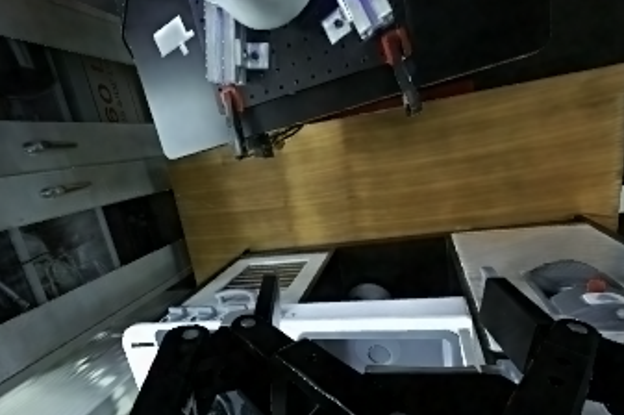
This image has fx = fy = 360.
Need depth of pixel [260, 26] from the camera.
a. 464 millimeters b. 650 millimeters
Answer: a. 464 millimeters
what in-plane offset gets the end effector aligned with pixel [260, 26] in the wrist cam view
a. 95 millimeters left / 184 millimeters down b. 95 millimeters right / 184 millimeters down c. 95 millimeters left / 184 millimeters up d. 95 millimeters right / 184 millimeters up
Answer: c. 95 millimeters left / 184 millimeters up
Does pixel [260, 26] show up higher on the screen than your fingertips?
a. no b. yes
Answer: b. yes
